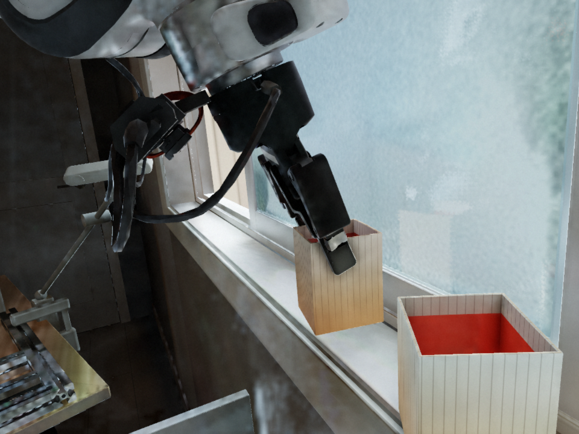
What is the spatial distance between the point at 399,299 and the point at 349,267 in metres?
0.074

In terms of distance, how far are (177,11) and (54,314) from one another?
1.161 m

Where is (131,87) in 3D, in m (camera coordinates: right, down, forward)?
(-0.618, -0.507, 1.619)

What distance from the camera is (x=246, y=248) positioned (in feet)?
2.295

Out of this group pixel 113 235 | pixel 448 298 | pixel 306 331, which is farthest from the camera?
pixel 306 331

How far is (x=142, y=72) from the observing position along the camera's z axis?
1124 mm

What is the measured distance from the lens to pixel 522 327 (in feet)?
0.749

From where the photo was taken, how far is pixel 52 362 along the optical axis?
865 mm

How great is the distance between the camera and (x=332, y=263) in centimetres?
32.5

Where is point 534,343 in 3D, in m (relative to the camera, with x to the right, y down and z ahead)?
(0.136, 0.070, 0.214)

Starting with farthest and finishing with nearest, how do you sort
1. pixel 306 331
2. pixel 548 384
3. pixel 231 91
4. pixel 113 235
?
pixel 306 331
pixel 231 91
pixel 113 235
pixel 548 384

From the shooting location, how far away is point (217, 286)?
69.9cm

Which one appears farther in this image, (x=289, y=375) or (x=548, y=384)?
(x=289, y=375)

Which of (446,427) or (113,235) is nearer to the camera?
(446,427)

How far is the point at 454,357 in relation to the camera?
19.6cm

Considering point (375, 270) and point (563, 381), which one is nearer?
point (563, 381)

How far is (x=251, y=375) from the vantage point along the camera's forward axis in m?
0.647

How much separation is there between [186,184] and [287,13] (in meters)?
0.986

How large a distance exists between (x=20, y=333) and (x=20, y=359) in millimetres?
164

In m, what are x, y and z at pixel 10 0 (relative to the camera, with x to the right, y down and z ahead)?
(-0.178, -0.138, 0.269)

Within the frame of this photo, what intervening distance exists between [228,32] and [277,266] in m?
0.391

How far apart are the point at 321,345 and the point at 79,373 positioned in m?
0.721

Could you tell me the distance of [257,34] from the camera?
255mm
